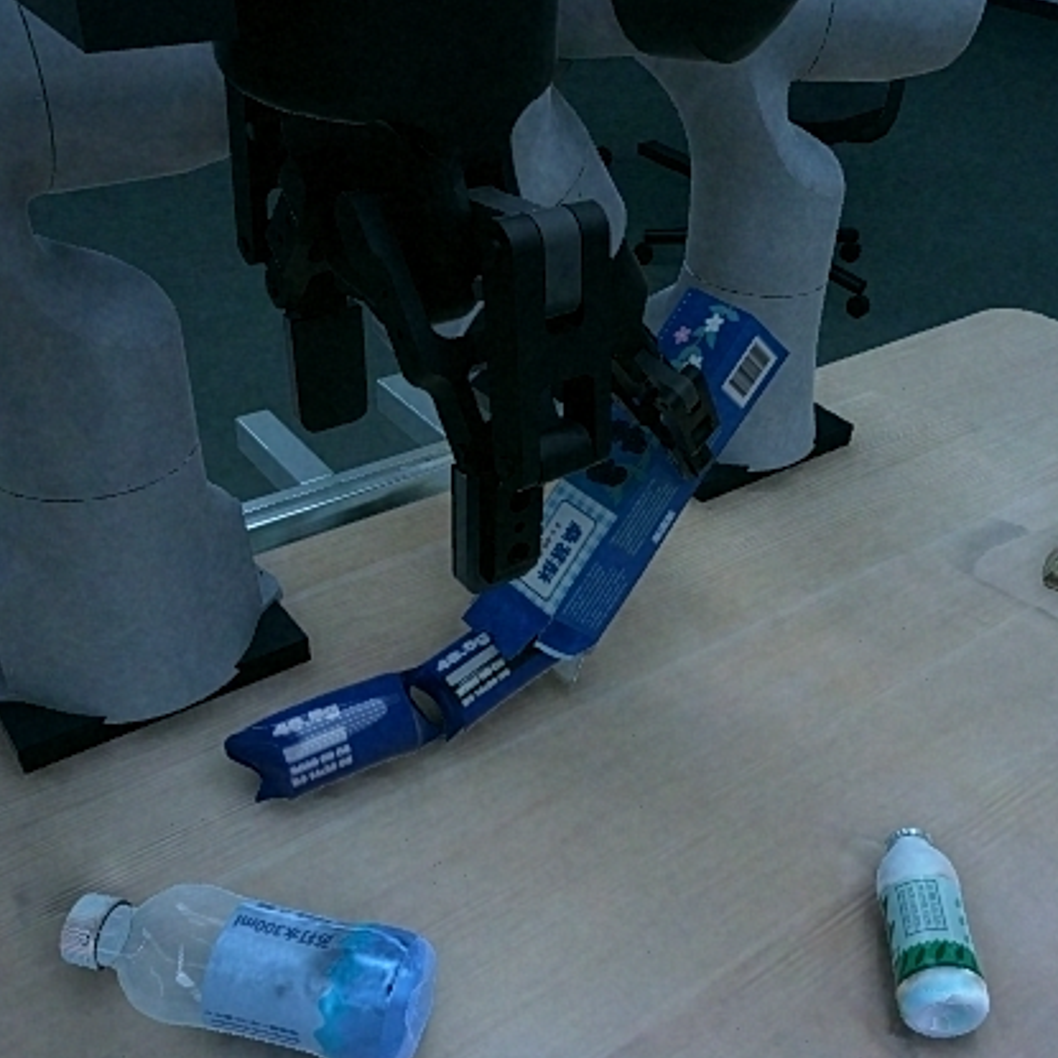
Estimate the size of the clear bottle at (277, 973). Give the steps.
Real size ≈ 15.0 cm
Edge pixels: (102, 930), (430, 1012)
Size in the image = sqrt((430 - 102)^2 + (1012 - 930)^2) = 338 px
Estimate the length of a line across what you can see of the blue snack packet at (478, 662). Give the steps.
Real size ≈ 4.5 cm
Edge pixels: (461, 637), (505, 700)
Size in the image = sqrt((505 - 461)^2 + (700 - 637)^2) = 77 px
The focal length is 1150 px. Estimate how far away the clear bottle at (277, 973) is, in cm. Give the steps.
Distance = focal length * real size / size in the image = 1150 * 15.0 / 338 = 51.0 cm
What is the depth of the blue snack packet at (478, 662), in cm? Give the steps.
Distance = focal length * real size / size in the image = 1150 * 4.5 / 77 = 67.2 cm
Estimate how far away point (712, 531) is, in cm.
86.9
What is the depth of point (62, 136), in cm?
48.4
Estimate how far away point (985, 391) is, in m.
1.086
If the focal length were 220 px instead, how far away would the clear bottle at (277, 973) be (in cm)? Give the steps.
Distance = focal length * real size / size in the image = 220 * 15.0 / 338 = 9.8 cm
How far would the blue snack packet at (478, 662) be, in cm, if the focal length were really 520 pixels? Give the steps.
Distance = focal length * real size / size in the image = 520 * 4.5 / 77 = 30.4 cm
